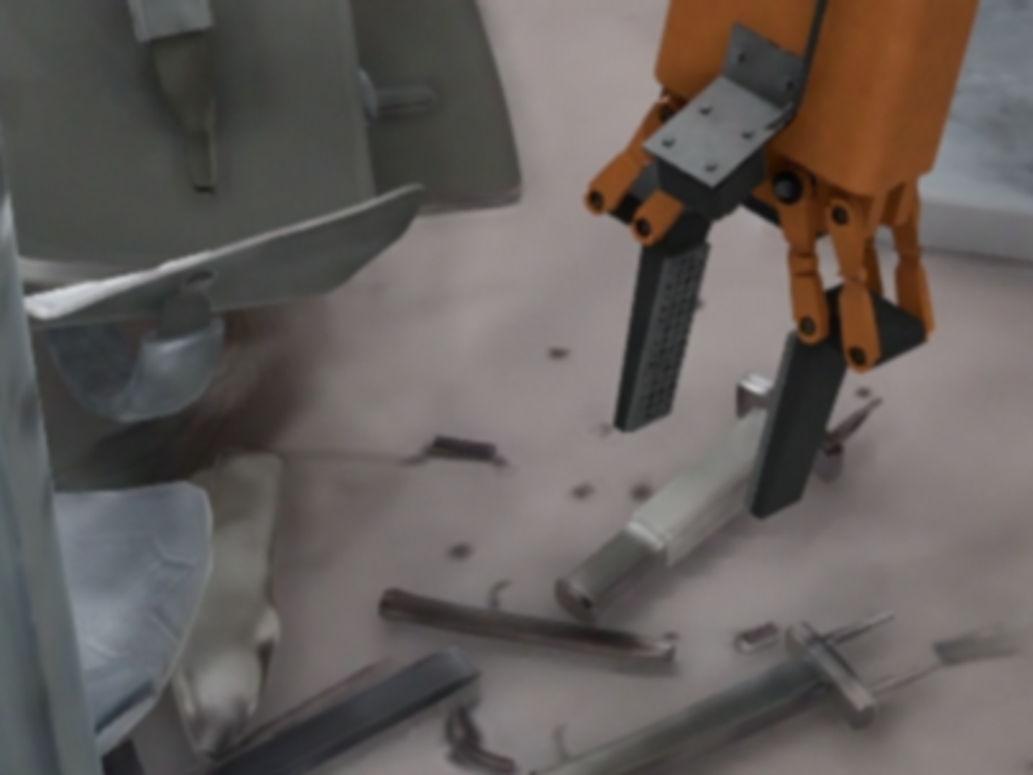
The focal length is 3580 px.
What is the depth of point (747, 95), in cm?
102.1
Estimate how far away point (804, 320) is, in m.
1.047
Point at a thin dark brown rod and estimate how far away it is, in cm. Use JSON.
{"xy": [548, 630], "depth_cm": 108.9}
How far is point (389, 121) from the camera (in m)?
1.257
